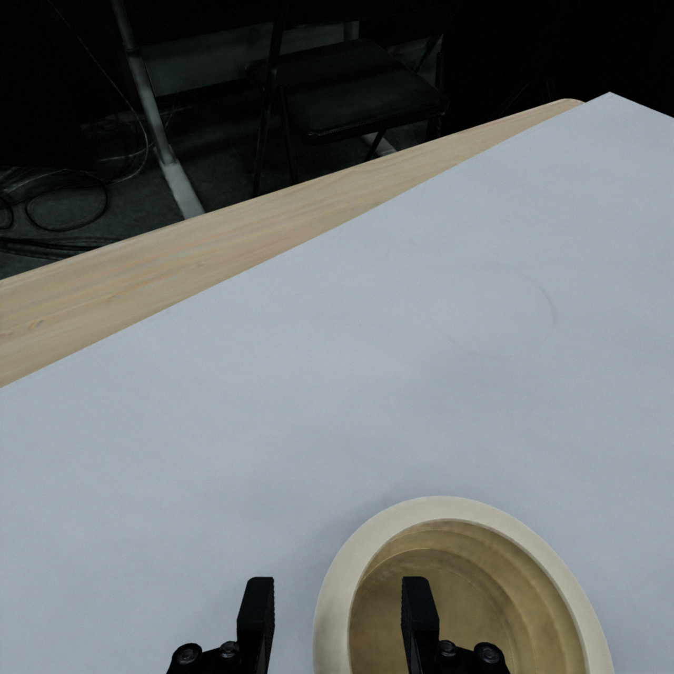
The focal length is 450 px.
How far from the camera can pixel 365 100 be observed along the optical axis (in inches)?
42.39

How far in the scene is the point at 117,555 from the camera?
26.2 centimetres

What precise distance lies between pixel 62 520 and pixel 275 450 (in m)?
0.133

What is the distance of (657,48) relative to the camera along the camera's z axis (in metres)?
1.252

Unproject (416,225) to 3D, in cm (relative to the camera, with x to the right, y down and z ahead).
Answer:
(7.5, -10.5, 42.9)

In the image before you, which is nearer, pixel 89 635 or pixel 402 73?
pixel 89 635

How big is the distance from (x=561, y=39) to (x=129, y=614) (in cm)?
161.8

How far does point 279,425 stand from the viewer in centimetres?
30.8

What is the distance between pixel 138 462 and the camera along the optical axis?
0.297 meters

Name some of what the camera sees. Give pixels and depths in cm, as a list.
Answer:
- folding chair [326,88]: 111.3 cm

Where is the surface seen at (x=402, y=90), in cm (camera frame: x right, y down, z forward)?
(15.9, -60.1, 110.9)

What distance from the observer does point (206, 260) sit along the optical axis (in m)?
0.455

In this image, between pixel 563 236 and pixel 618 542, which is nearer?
pixel 618 542

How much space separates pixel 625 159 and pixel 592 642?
1.610ft

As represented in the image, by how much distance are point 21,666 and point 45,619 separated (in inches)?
0.82

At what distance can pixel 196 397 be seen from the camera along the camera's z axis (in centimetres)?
32.5

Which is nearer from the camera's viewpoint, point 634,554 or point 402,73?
point 634,554

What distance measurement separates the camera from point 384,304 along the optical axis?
0.370 m
